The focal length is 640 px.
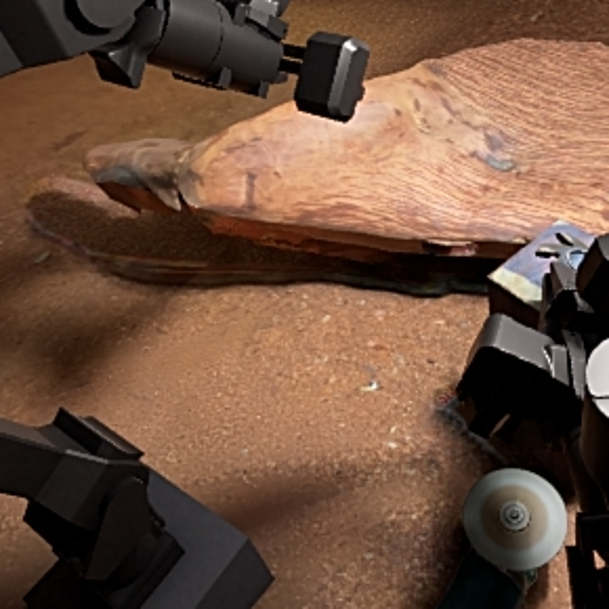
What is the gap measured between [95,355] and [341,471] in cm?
41.0

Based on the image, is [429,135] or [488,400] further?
[429,135]

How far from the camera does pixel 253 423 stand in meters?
0.811

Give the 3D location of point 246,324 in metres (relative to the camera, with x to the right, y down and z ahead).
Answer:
(-0.075, 0.021, 0.928)

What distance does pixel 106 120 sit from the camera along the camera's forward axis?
1.357 metres

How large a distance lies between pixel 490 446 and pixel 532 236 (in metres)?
0.241

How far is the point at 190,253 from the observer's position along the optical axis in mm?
1065

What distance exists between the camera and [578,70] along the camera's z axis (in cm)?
89.1

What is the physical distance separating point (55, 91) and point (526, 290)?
1302 millimetres

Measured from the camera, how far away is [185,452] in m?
0.812

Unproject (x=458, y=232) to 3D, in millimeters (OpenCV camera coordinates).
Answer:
(184, -88, 739)

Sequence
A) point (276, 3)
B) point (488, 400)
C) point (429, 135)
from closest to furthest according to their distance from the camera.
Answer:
point (488, 400) < point (276, 3) < point (429, 135)

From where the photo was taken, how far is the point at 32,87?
155.1 centimetres

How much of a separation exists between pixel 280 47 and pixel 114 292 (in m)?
0.627

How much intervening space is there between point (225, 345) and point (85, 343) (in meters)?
0.214

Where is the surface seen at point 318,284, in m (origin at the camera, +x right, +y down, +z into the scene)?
(0.023, -0.033, 0.920)

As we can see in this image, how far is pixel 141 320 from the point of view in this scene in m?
0.984

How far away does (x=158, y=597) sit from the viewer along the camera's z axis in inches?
23.72

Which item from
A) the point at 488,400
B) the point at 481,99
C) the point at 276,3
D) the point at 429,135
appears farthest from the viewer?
the point at 481,99

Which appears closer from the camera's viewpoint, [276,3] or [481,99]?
[276,3]

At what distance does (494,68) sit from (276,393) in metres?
0.569

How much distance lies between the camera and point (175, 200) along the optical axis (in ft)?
2.684
